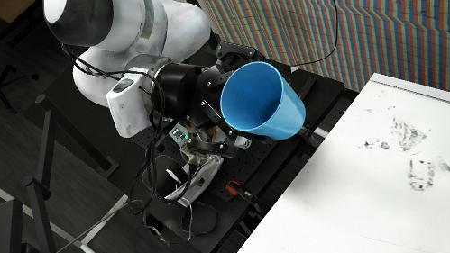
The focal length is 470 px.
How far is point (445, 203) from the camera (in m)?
0.467
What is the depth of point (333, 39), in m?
2.019
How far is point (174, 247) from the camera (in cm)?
230.3
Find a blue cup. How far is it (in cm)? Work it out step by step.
Location: (258, 84)
Endpoints: (231, 75), (292, 136)
Size in pixels = √((292 − 231)² + (136 − 75)²) = 86 px
True size ≈ 10.0 cm
Depth = focal length × true size ÷ size in pixels = 470 × 10.0 ÷ 86 = 54.7 cm
